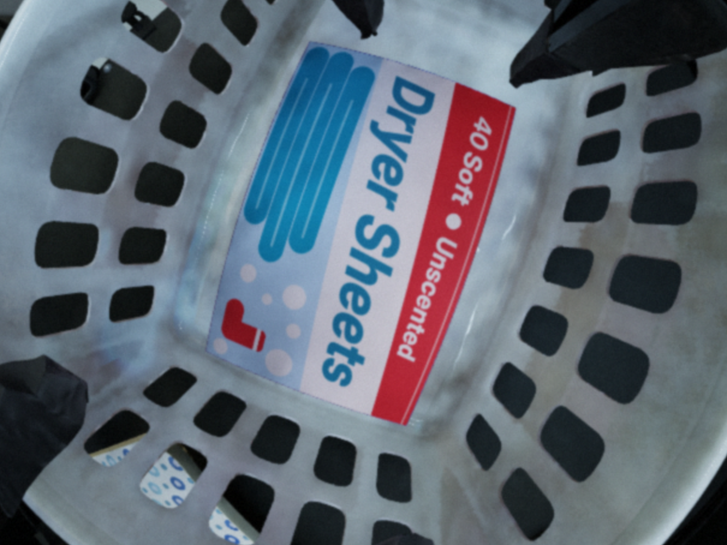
The range from the camera to the point at column 546, row 411 is 84 millimeters.
The camera depth at the point at column 614, row 127 is 85 millimeters.
When the point at column 483, row 246 and the point at column 703, row 243 are compared by camera distance, the farther is the point at column 483, row 246.
In camera coordinates, the point at column 558, row 316 has a depth of 138 millimeters.
In camera coordinates, the point at column 428, row 193 has a depth of 97 millimeters.
